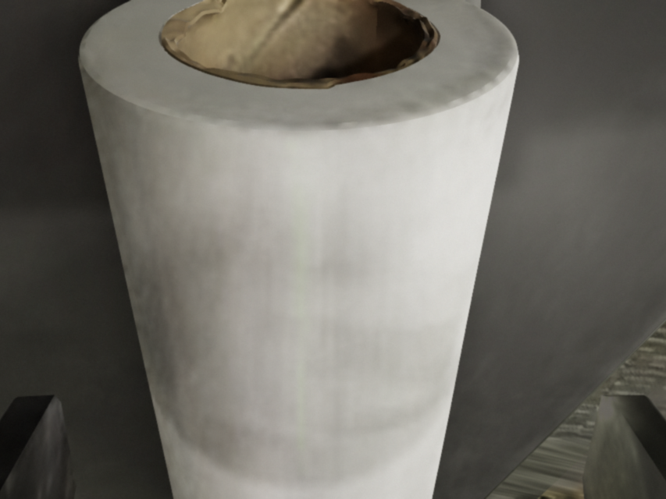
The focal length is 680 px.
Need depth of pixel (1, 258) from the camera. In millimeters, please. Approximately 162 mm
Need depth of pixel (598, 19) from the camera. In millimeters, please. Approximately 138 mm
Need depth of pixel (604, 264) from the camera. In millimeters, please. Approximately 179 mm
